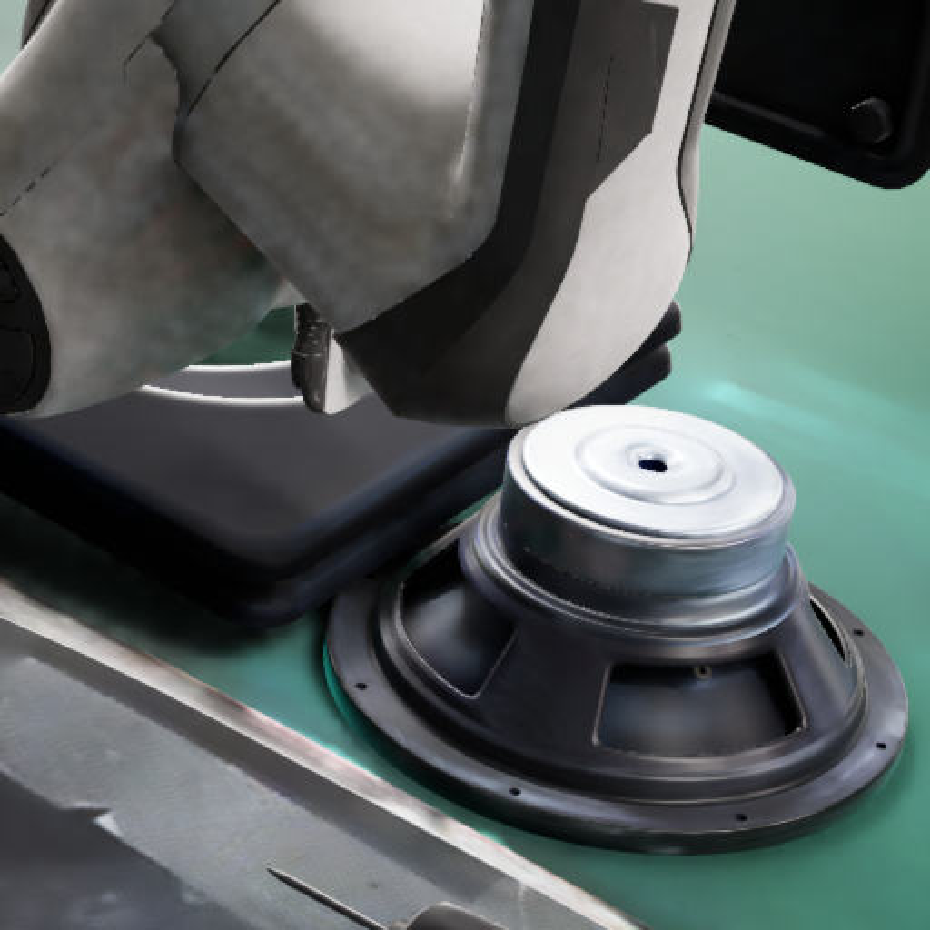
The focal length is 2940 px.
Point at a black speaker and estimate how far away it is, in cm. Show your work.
Location: (722, 667)
Edges: (484, 505), (786, 842)
Size in the image = sqrt((786 - 484)^2 + (842 - 505)^2) = 453 px
True size: about 16.0 cm
Distance = focal length * true size / size in the image = 2940 * 16.0 / 453 = 103.8 cm
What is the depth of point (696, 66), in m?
0.663
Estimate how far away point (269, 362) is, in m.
1.237
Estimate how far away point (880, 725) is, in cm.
102.7
